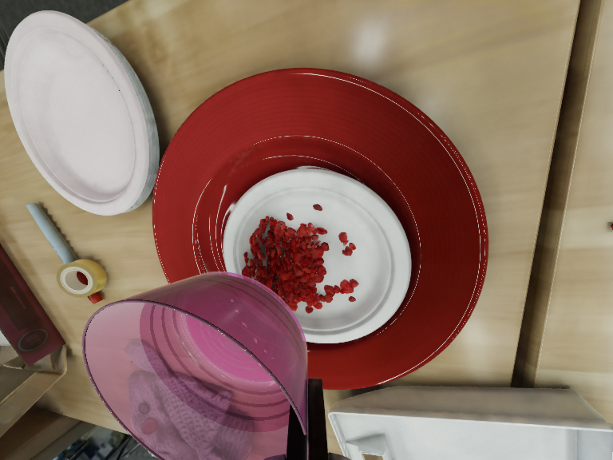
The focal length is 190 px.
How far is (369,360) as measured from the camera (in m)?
0.166

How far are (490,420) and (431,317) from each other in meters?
0.096

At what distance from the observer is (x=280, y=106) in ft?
0.401

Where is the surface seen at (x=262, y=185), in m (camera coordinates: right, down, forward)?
(-0.032, -0.033, 0.141)

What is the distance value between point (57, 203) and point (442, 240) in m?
0.405

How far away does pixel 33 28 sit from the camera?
145mm

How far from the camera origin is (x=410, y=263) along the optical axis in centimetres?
13.6

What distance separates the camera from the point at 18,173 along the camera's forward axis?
232 millimetres

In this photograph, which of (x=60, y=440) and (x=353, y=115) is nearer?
(x=353, y=115)

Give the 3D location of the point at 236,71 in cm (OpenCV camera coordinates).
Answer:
(-5.2, -11.7, 14.2)

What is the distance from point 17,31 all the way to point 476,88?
0.335 meters

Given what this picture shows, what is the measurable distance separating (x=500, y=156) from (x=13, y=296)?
0.606 metres

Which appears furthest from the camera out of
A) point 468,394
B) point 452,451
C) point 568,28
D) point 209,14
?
point 452,451

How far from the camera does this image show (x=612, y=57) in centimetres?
9.9

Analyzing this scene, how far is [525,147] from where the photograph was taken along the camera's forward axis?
117mm

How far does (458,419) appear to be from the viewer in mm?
153

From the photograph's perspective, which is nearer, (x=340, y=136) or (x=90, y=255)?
(x=340, y=136)

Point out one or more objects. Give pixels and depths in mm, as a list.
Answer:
- white plate (67, 73): 165 mm
- marker pen (64, 248): 243 mm
- red pellets (279, 271): 162 mm
